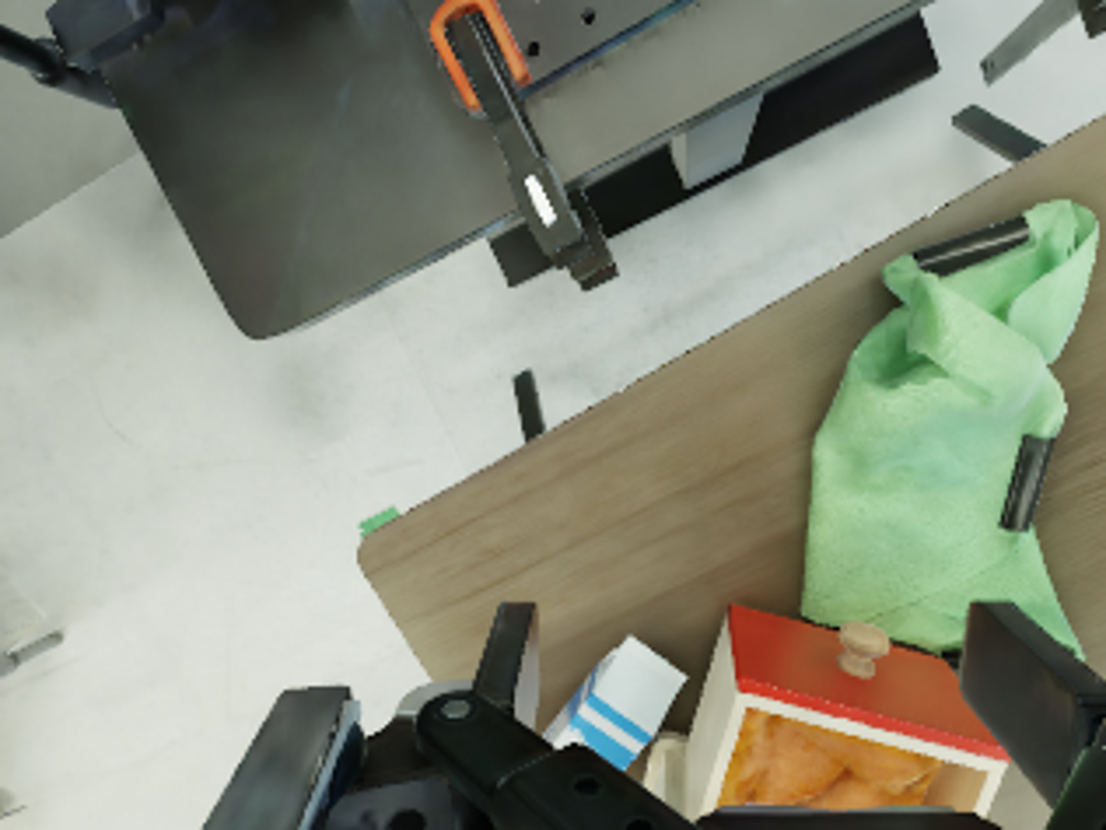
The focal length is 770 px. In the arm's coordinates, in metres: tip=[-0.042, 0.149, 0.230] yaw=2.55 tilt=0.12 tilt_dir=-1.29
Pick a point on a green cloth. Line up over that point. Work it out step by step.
Green cloth: at (943, 443)
Spot straight below the gripper: (707, 447)
Error right in the picture: about 0.103 m
Error up in the picture: about 0.009 m
Picture right, in the arm's axes = (cos(yaw), sin(yaw)) = (cos(2.55), sin(2.55)) = (-0.830, 0.558)
Picture up, in the arm's axes = (-sin(yaw), cos(yaw)) = (-0.558, -0.830)
Move = error right * picture right + error up * picture up = 0.103 * (-0.830, 0.558) + 0.009 * (-0.558, -0.830) = (-0.091, 0.050) m
Goal = tip + move = (-0.042, 0.149) + (-0.091, 0.050) = (-0.133, 0.199) m
Distance to move = sqrt((-0.091)^2 + 0.050^2) = 0.104 m
Already lined up (within 0.02 m)? 0.104 >= 0.02, so no
